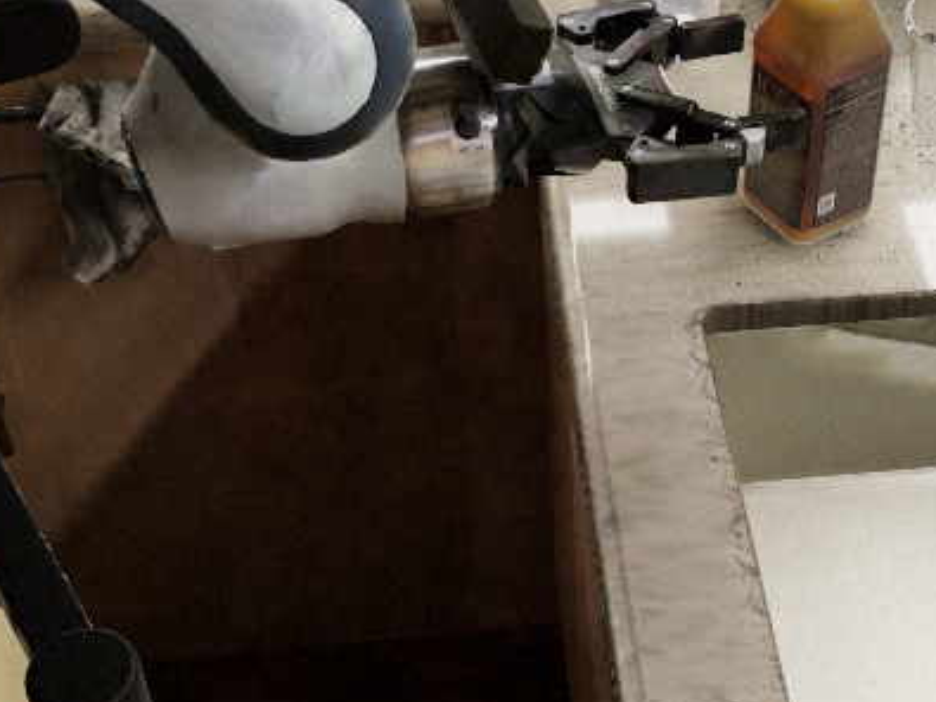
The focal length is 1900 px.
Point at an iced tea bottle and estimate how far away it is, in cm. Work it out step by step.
Pixel: (840, 60)
Endpoints: (751, 73), (888, 93)
Size in pixels = sqrt((888 - 751)^2 + (93 - 73)^2) = 138 px
True size: about 7.6 cm
Distance = focal length * true size / size in pixels = 1900 * 7.6 / 138 = 104.6 cm
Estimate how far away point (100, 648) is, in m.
0.575
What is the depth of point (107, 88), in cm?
132.2
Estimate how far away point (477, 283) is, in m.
1.531
